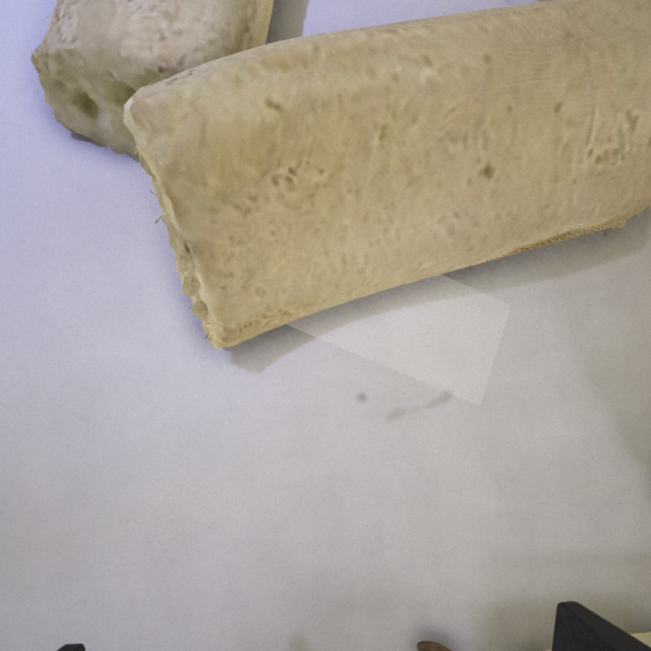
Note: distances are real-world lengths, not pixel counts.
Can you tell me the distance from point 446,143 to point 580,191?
1.68 inches

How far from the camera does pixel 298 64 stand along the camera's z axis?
16.5cm

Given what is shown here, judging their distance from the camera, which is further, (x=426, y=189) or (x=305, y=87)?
(x=426, y=189)

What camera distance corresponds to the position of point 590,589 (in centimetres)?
21.0

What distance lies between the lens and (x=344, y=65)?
0.551ft

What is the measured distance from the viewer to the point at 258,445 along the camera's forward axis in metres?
0.215

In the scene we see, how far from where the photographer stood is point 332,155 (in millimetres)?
180

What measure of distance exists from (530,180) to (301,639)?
15.6 cm

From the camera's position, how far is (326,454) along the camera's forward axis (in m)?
0.215

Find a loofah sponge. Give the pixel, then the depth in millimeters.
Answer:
(289, 203), 183 millimeters

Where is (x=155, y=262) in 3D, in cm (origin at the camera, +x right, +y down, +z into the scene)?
(-5.7, -2.1, 22.4)

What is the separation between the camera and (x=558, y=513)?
21.4cm

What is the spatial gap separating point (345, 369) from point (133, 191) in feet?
0.313

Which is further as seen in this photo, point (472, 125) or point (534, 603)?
point (534, 603)

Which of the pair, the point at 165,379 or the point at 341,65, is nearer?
the point at 341,65

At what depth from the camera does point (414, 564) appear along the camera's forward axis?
0.689 feet

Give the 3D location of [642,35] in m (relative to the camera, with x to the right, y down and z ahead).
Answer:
(0.085, -0.078, 0.174)

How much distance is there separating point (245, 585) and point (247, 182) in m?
0.125
